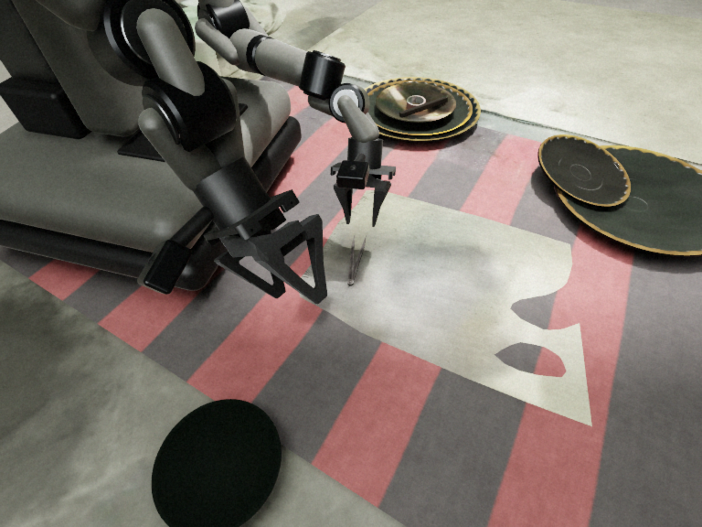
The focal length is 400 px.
Which is farther away in this picture, the surface at x=585, y=310 or the black disc @ x=244, y=449?
the surface at x=585, y=310

What is the distance between the surface at x=394, y=133 and the pale cloth @ x=464, y=283, measured point to point?
46.9 centimetres

From where the camera stands, is the surface at x=646, y=100 or the black plate @ x=566, y=162 closer?
the black plate @ x=566, y=162

What margin of depth does the surface at x=394, y=133 have over the surface at x=591, y=382?
40.5 centimetres

Depth-wise, which is further back, the pale cloth @ x=464, y=283 or the surface at x=443, y=458?
the pale cloth @ x=464, y=283

The black disc @ x=244, y=449 is how far from the black plate @ x=566, y=162?
85.8 centimetres

